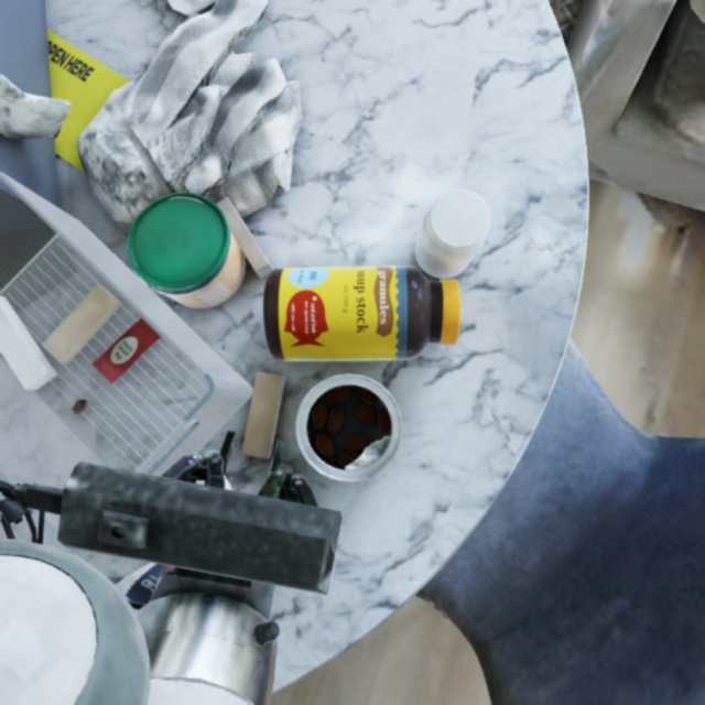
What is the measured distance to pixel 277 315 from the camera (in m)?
0.416

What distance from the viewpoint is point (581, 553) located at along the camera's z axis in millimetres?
715

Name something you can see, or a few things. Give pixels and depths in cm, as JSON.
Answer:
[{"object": "tub", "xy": [386, 451], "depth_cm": 42.0}, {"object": "wooden block", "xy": [253, 446], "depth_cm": 47.1}, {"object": "green lid", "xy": [181, 252], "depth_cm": 43.6}]

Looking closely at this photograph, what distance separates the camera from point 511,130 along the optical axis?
50.5 centimetres

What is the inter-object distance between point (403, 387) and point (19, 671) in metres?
0.371

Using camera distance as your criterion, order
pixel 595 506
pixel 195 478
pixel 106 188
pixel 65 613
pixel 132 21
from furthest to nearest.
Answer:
pixel 595 506
pixel 132 21
pixel 106 188
pixel 195 478
pixel 65 613

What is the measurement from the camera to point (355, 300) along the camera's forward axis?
0.413 metres

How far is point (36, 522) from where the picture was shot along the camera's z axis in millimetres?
489

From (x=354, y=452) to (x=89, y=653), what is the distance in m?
0.329

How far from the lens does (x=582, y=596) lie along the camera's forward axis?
2.179ft

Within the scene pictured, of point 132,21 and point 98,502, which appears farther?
point 132,21

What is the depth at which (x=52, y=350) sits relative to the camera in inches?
19.07

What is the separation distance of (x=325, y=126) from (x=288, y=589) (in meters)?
0.437

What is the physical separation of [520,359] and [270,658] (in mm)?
321

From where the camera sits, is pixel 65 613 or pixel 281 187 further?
pixel 281 187

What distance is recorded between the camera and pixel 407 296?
0.412 m

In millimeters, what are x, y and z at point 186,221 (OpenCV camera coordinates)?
(-139, -110, 443)

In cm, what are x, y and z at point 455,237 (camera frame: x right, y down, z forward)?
(7.8, -8.7, 40.0)
